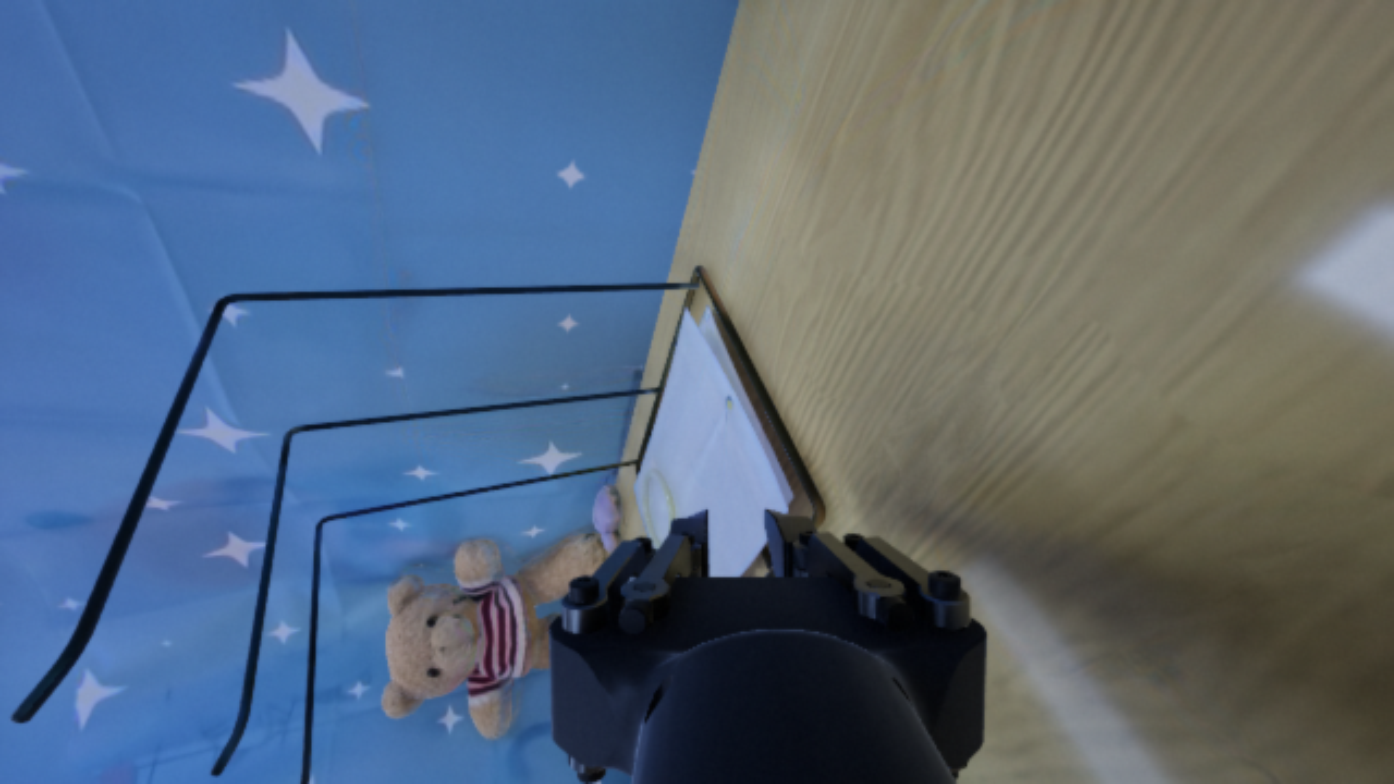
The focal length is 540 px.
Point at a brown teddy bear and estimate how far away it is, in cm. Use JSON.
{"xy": [443, 647], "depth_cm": 64.2}
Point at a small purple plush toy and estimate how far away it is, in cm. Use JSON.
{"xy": [608, 515], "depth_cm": 65.5}
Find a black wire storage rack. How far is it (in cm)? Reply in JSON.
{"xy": [59, 667], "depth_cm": 16.9}
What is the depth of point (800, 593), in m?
0.131
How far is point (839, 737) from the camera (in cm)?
6.5
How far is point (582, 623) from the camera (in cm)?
11.2
